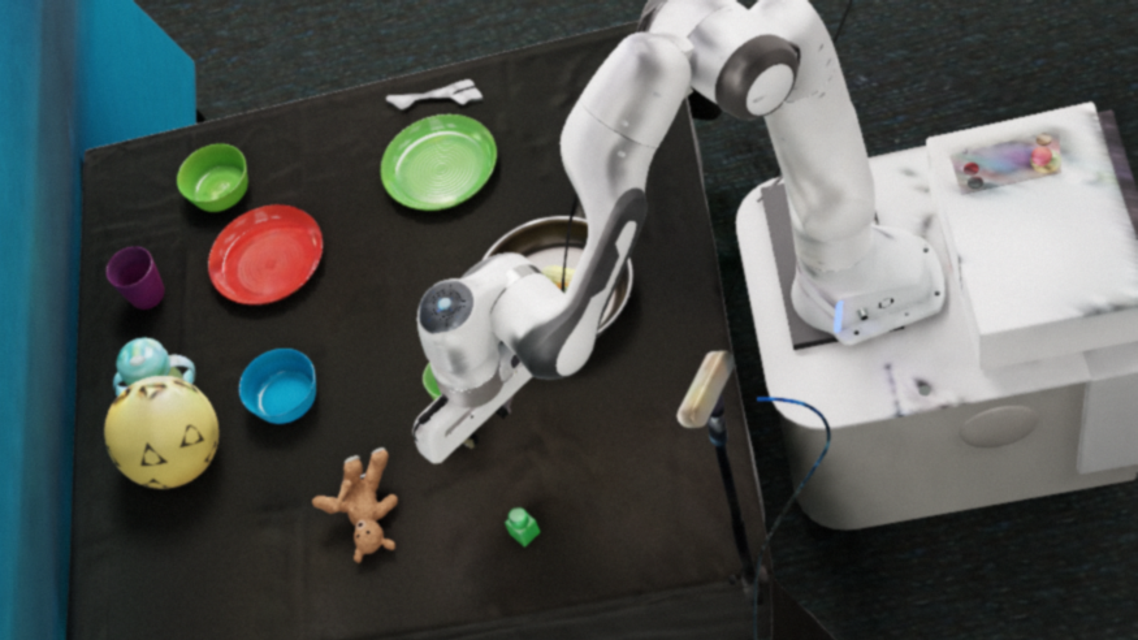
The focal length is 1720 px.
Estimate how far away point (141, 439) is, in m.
2.42
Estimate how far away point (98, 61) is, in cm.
311.4
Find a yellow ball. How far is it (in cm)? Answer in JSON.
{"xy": [158, 441], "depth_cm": 241.2}
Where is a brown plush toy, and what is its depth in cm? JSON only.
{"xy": [371, 540], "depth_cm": 236.6}
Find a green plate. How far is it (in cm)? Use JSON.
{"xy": [438, 165], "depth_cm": 271.5}
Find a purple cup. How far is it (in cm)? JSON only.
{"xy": [139, 263], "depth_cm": 269.3}
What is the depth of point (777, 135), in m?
2.21
